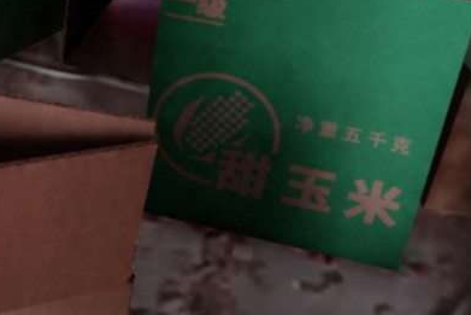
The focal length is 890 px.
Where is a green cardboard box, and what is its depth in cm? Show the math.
Pixel: (277, 136)
Edges: (155, 42), (447, 111)
Apparent size = √((447 - 155)² + (111 - 42)²) = 300 px
Physical size ≈ 25.2 cm
Depth = focal length × physical size / apparent size = 890 × 25.2 / 300 = 74.8 cm
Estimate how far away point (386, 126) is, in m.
0.763
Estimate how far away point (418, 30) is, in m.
0.719
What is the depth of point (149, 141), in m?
0.349
